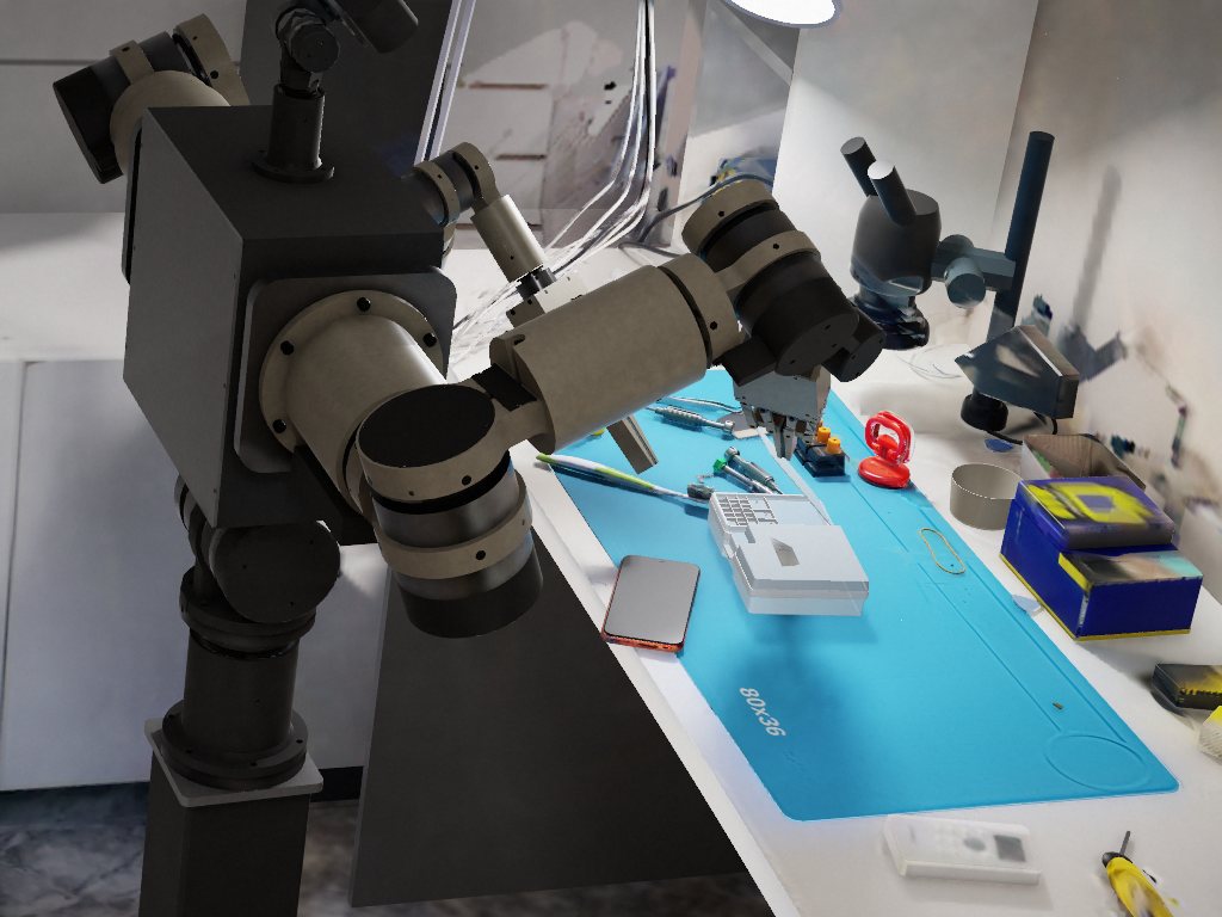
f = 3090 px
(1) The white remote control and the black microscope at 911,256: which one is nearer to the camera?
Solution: The white remote control
